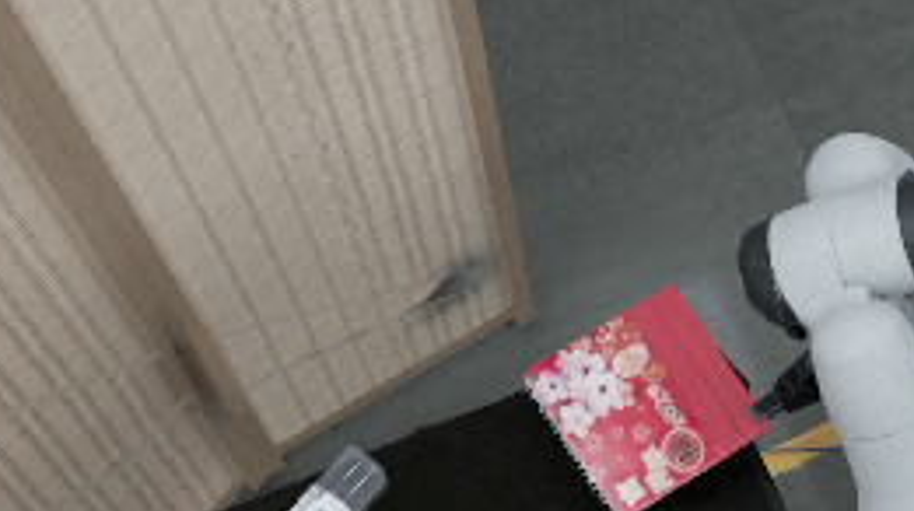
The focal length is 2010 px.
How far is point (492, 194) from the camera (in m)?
2.826
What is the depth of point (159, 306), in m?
2.533
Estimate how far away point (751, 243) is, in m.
1.896
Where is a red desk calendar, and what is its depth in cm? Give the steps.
Pixel: (635, 376)
Edge pixels: (567, 451), (721, 354)
Apparent size = √((721 - 567)² + (451 - 354)²) = 182 px
Real size ≈ 21.1 cm
Distance from the camera = focal length · real size / apparent size = 2010 · 21.1 / 182 = 233.0 cm
